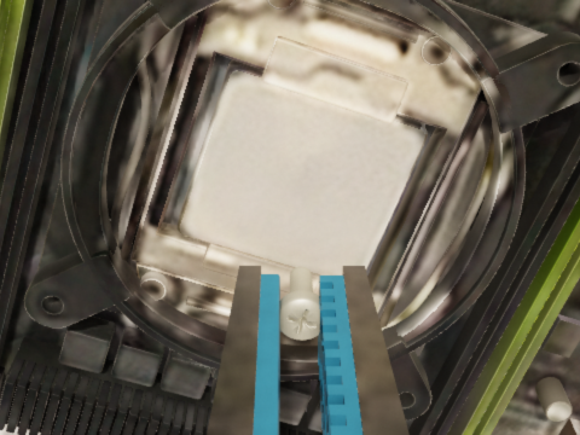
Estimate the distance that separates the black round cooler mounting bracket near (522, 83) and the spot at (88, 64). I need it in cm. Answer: ~8.2cm
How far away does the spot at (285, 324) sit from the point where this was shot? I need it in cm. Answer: ~13.7cm
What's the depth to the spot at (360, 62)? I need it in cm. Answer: ~15.8cm
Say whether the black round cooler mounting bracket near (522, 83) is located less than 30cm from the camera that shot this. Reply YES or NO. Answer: YES
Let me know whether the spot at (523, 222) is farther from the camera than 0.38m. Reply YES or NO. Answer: NO
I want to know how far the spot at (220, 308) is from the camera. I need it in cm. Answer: ~18.2cm
